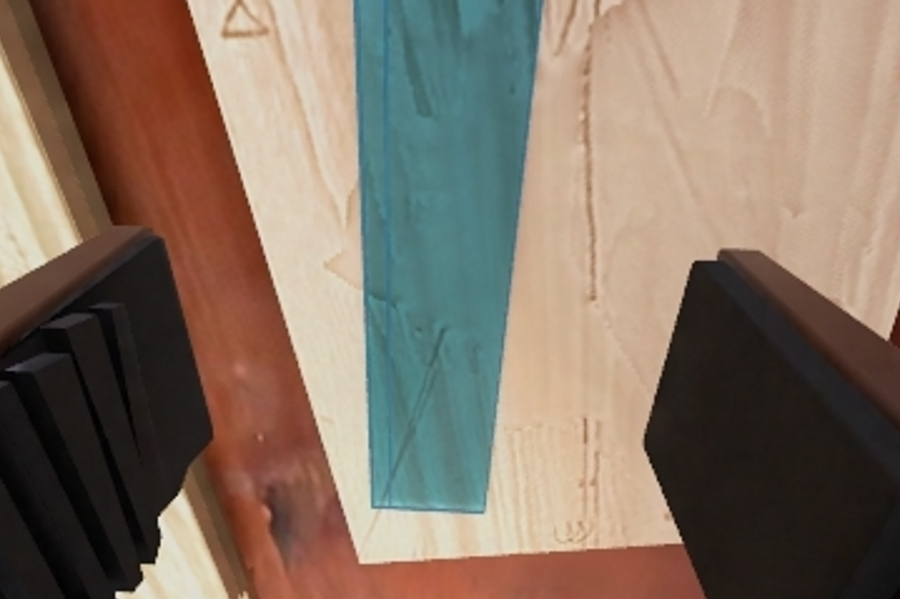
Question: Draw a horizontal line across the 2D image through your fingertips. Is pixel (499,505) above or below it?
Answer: below

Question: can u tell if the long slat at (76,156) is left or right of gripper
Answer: left

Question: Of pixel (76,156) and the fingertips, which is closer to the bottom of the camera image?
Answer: the fingertips

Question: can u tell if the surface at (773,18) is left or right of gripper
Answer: right

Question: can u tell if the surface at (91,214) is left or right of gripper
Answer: left

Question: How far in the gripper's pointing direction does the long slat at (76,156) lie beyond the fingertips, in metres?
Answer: 0.072

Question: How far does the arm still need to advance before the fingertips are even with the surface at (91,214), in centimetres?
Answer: 7.0

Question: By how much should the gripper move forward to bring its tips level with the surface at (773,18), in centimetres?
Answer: 6.4

